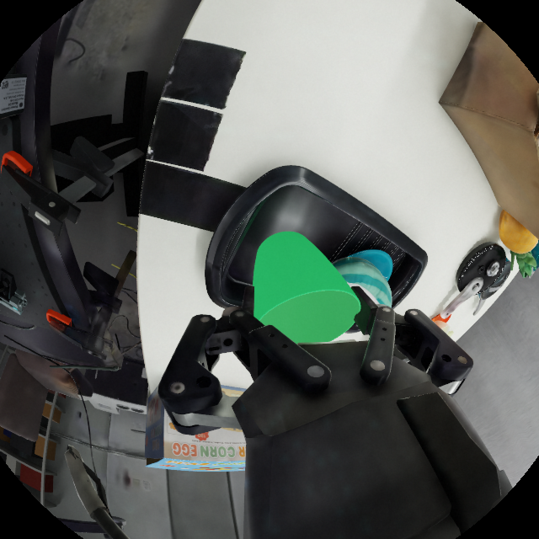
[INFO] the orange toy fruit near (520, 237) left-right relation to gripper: right
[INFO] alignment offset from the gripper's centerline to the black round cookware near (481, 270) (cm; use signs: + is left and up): (-34.5, -1.8)
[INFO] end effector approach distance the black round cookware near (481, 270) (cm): 8.1
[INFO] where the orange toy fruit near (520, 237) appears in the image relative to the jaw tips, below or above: above
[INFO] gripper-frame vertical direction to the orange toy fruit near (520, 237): up
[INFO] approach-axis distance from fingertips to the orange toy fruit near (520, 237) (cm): 2.5
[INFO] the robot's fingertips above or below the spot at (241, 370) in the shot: above
